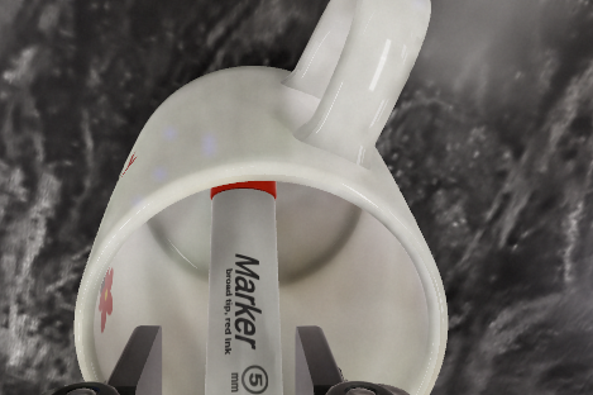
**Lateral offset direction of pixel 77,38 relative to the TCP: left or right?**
Should be left.

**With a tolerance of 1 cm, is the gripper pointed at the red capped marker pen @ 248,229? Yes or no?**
no

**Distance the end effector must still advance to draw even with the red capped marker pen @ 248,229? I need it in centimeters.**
Around 3.4 cm forward.

